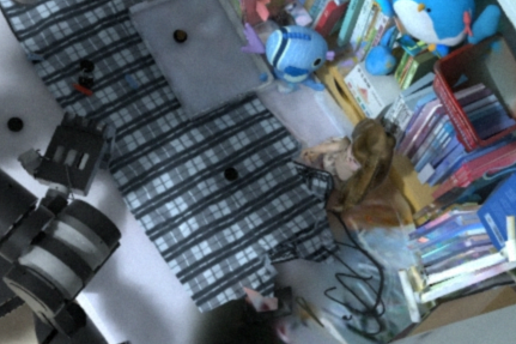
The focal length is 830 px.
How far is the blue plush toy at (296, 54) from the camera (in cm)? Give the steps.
Real span ≈ 17.9 cm
Edges: (247, 42), (324, 62)
Apparent span = √((324 - 247)² + (62 - 42)²) = 80 px
Depth = focal length × real span / apparent span = 830 × 17.9 / 80 = 185.7 cm
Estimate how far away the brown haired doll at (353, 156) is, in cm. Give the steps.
Real span ≈ 14.1 cm
Edges: (342, 138), (374, 190)
Apparent span = √((374 - 342)² + (190 - 138)²) = 61 px
Depth = focal length × real span / apparent span = 830 × 14.1 / 61 = 191.9 cm
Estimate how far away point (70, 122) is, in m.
1.689
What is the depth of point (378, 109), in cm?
191.2
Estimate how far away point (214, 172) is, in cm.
190.1
